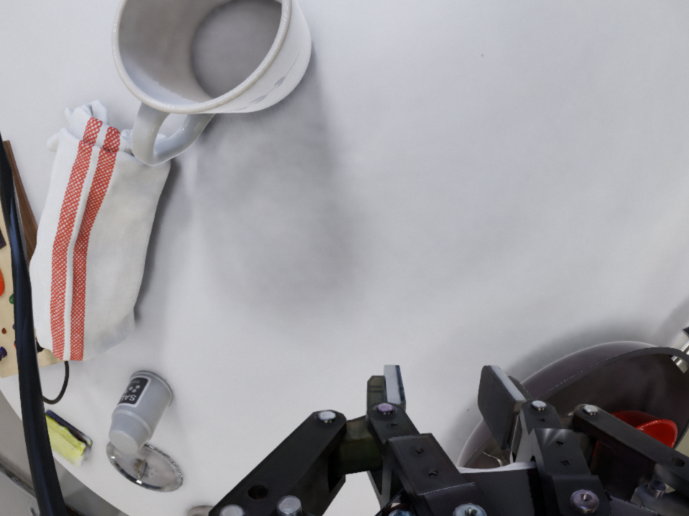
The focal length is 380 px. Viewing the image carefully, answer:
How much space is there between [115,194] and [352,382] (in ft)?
0.758

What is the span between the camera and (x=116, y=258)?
0.221 metres

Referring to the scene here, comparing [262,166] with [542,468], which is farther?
[262,166]

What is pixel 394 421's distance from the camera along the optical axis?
0.107m

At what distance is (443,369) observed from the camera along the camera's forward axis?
308 millimetres

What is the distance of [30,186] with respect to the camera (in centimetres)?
24.3

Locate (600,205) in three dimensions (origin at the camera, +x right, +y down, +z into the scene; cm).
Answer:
(20.0, -4.5, 25.3)

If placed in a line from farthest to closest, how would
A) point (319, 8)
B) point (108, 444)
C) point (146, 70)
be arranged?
point (108, 444) > point (319, 8) > point (146, 70)

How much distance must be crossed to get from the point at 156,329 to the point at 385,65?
0.265 metres

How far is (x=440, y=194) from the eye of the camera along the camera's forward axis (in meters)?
0.253

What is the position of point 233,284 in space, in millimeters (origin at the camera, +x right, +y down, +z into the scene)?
(-82, 19, 277)

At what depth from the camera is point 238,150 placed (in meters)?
0.242

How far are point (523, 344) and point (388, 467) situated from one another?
25.5cm

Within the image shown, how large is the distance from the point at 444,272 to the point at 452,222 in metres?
0.039

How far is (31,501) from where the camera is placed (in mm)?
666

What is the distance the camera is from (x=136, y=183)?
0.665 feet

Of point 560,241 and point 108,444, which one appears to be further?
point 108,444
